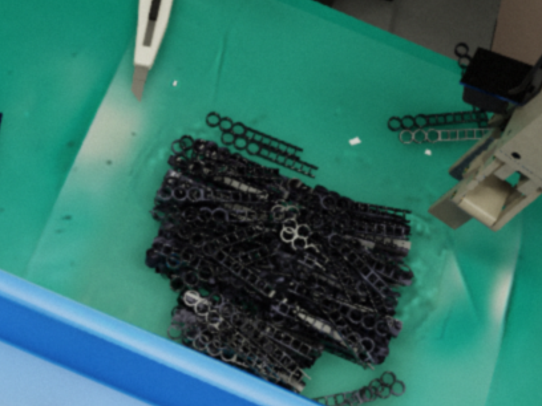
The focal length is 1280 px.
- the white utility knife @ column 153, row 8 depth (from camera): 87.2 centimeters
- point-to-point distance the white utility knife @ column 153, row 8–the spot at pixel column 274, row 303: 22.4 centimeters
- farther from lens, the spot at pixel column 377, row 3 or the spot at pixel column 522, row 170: The spot at pixel column 377, row 3
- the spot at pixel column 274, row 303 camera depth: 80.0 centimeters
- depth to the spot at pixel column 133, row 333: 75.0 centimeters
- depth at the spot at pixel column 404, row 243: 84.1 centimeters
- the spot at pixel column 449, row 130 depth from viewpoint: 87.6 centimeters
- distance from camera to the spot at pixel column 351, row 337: 80.9 centimeters
